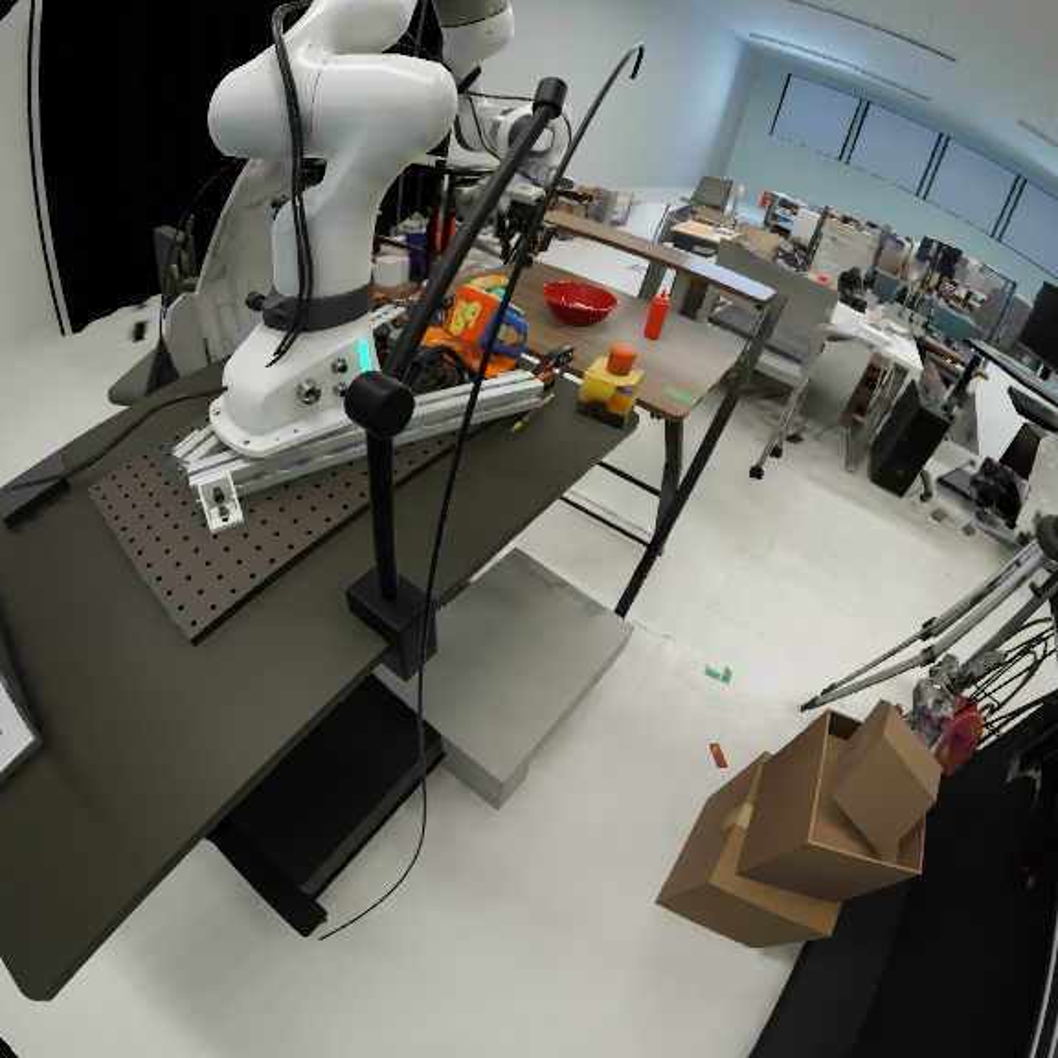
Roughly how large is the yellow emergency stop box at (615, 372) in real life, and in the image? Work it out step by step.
Actual size ≈ 11.8 cm
Edge pixels: (599, 422), (625, 343)
Size in pixels = √((625 − 599)² + (422 − 343)²) = 83 px
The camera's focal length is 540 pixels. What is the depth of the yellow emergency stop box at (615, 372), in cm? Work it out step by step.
Depth = focal length × actual size / size in pixels = 540 × 11.8 / 83 = 76.8 cm
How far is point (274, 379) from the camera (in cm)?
46.9
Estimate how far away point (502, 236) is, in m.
0.99
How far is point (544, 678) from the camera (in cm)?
103.9
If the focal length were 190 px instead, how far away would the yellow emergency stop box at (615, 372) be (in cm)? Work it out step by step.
Depth = focal length × actual size / size in pixels = 190 × 11.8 / 83 = 27.0 cm
